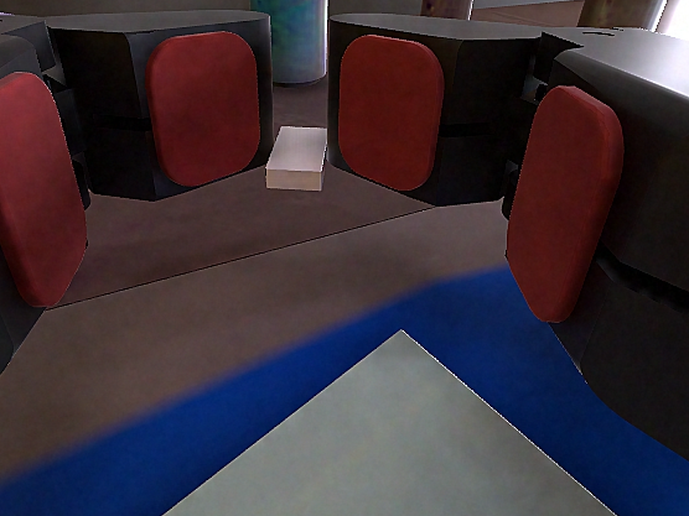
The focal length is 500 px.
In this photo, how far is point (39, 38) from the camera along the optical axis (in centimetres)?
9.7

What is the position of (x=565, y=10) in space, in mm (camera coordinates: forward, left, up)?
(515, -225, 253)

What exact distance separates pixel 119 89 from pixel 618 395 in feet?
0.36

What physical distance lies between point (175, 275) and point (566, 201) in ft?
0.40

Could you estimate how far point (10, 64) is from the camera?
0.07 meters

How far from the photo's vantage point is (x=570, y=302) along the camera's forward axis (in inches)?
2.91

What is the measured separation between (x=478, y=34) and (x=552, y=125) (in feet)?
0.14

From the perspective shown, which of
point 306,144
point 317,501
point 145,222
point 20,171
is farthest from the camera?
point 145,222

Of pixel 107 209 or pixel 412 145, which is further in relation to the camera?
pixel 107 209

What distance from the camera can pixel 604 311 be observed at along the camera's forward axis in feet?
0.22

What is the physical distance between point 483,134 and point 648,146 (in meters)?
0.06

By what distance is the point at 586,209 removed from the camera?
0.07 m

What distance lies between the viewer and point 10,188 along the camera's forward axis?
0.07 metres

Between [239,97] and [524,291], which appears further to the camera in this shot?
[239,97]

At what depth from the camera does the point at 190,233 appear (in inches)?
6.94

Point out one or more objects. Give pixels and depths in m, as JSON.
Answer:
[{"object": "small white box", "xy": [299, 155], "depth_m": 0.137}]

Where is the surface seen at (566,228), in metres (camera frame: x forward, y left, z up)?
(0.073, -0.032, 0.004)

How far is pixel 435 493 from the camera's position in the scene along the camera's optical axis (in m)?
0.10
